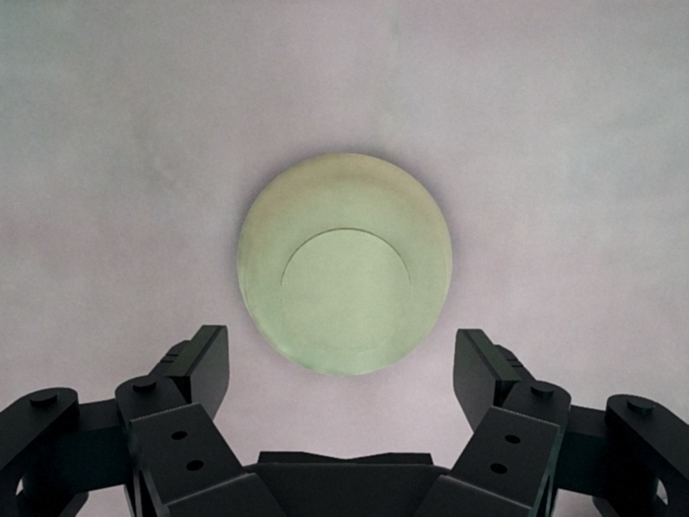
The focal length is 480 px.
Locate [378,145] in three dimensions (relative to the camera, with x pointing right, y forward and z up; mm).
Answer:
(17, 246, 58)

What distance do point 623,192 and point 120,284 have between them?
27.5 cm

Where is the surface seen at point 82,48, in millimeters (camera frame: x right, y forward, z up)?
(-128, 233, 103)

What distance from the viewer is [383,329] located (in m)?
0.21

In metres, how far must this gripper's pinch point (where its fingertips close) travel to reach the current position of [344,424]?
0.15

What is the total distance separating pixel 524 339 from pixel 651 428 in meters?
0.18

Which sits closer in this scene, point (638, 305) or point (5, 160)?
point (5, 160)

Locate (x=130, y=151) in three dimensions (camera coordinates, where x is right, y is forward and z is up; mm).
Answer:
(-110, 244, 55)

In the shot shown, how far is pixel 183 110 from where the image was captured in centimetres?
24.0

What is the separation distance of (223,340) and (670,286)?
0.25m

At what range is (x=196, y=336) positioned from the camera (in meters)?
0.14

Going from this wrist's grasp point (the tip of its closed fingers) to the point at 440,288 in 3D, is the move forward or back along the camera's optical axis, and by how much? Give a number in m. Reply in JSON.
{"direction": "forward", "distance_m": 0.064}

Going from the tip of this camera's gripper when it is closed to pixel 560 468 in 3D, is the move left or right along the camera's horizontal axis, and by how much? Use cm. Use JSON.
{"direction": "right", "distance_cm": 4.7}

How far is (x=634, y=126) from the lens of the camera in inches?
9.63

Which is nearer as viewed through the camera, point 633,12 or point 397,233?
point 397,233

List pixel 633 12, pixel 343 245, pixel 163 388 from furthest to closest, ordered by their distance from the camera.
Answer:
pixel 633 12, pixel 343 245, pixel 163 388

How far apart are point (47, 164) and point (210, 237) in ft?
0.29

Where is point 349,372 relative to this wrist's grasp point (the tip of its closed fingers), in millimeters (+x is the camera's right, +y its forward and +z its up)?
(3, 72, -23)

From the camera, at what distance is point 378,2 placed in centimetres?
22.9

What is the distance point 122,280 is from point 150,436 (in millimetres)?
203

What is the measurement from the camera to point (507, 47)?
0.772ft

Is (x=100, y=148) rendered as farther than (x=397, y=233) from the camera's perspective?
Yes

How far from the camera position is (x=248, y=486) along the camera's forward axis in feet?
0.21

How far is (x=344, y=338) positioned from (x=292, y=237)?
50 millimetres

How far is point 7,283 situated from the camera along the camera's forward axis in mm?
260

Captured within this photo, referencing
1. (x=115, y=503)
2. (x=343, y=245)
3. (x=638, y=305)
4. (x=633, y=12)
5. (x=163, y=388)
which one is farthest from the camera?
(x=115, y=503)

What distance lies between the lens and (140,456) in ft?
0.25
